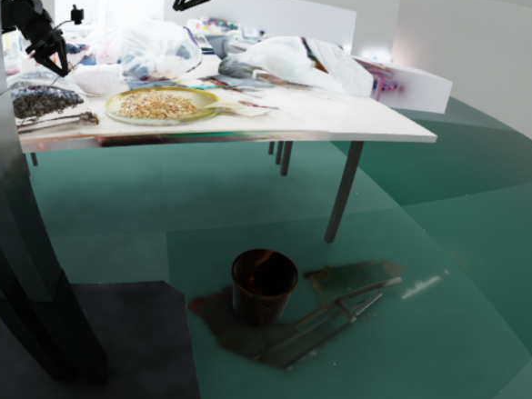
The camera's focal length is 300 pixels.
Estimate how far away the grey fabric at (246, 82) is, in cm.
118.6
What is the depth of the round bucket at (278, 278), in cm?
103.3
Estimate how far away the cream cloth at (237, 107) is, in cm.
82.1
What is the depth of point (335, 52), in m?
1.234
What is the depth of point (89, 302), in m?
0.777
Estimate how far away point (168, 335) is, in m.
0.725
